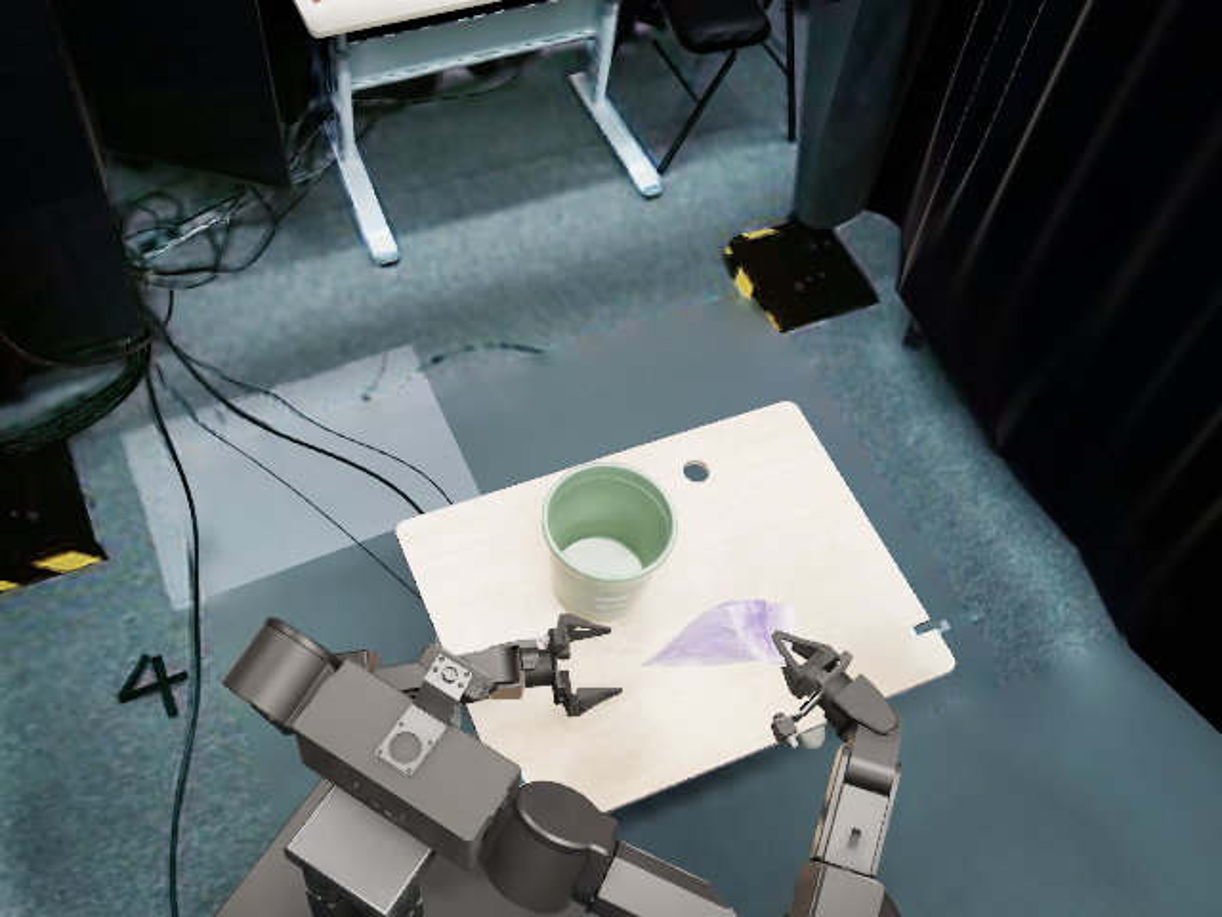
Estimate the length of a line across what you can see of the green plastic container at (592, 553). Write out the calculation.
Real size ≈ 20.6 cm
Opposite edges: (542, 510), (658, 568)
Apparent size = √((658 - 542)² + (568 - 510)²) = 130 px
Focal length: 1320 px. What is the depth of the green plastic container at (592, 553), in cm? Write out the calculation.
Depth = focal length · real size / apparent size = 1320 · 20.6 / 130 = 209.2 cm
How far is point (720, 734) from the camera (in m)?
2.128
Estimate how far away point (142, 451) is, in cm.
304.5
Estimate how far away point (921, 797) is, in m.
2.778
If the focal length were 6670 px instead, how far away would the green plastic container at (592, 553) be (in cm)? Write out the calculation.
Depth = focal length · real size / apparent size = 6670 · 20.6 / 130 = 1056.9 cm
